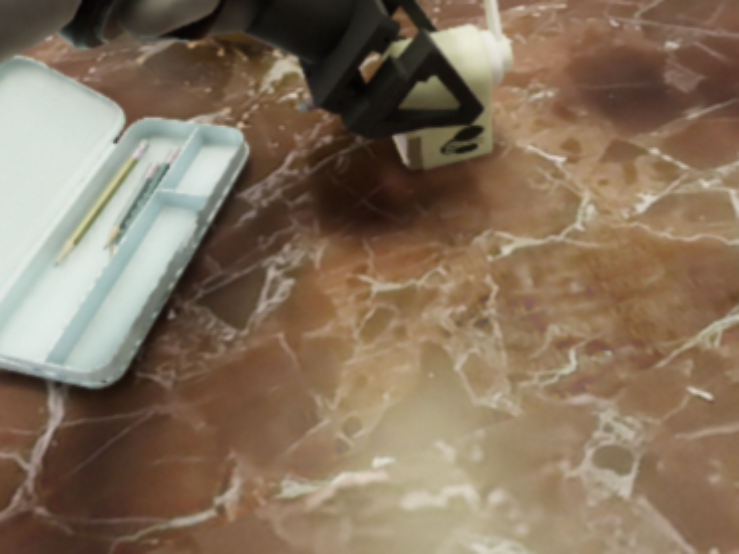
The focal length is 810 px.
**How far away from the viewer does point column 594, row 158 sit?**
approx. 0.524 metres

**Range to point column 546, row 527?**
approx. 0.381 metres

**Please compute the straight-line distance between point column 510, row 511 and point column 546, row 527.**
approx. 0.017 metres

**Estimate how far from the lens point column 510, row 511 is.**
approx. 0.388 metres

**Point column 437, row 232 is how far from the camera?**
approx. 0.499 metres

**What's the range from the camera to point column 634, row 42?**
approx. 0.597 metres

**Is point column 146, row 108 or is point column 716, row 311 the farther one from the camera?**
point column 146, row 108

